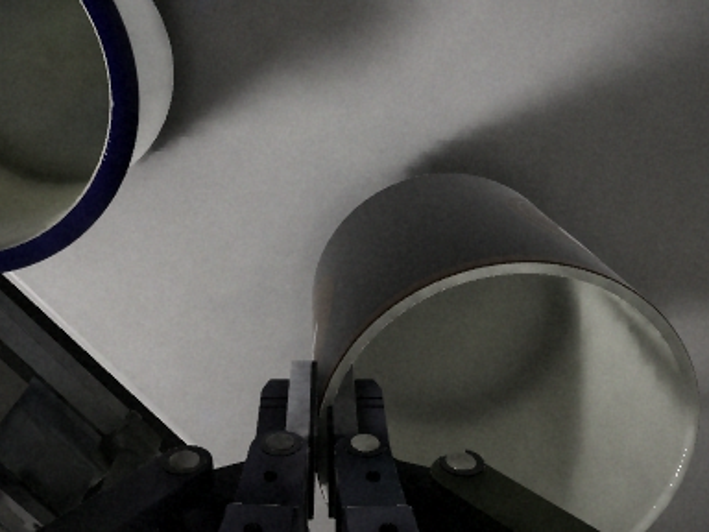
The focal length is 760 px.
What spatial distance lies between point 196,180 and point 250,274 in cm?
3.9

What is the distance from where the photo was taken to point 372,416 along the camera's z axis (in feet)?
0.568

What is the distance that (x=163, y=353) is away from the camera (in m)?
0.284

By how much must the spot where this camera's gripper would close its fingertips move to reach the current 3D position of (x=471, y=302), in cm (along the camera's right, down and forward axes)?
(4.6, -2.1, 5.3)

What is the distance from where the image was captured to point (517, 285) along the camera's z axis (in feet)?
0.818

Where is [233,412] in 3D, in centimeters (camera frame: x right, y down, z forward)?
(-4.7, 5.7, 29.3)

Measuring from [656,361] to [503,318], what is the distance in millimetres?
69

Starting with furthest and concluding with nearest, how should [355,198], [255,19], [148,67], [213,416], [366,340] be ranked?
[213,416]
[355,198]
[255,19]
[148,67]
[366,340]

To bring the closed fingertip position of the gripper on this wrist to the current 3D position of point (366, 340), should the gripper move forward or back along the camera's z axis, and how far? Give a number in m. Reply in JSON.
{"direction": "back", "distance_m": 0.032}

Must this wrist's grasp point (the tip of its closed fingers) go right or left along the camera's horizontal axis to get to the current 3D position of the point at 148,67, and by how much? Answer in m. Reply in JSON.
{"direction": "left", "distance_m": 0.050}

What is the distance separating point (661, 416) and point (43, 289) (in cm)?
20.9

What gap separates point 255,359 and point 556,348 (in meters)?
0.109

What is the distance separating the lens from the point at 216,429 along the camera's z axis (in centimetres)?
29.5

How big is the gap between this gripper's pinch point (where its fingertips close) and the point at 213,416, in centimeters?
10.9

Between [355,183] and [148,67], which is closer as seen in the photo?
[148,67]

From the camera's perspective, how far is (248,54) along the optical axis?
25.1cm

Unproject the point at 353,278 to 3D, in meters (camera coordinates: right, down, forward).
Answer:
(0.000, 0.003, 0.196)

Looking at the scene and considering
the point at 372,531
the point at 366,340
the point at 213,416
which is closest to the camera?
the point at 372,531

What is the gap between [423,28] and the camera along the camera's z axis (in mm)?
251

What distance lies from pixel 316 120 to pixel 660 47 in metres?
0.116

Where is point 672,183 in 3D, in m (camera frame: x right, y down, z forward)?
(0.111, -0.029, 0.271)

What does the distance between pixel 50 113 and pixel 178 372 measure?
0.342ft

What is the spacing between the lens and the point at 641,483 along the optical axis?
195mm

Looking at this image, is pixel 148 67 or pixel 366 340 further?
pixel 148 67

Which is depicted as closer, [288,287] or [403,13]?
[403,13]

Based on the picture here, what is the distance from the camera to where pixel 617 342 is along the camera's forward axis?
21.4 cm

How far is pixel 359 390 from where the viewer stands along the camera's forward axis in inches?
7.25
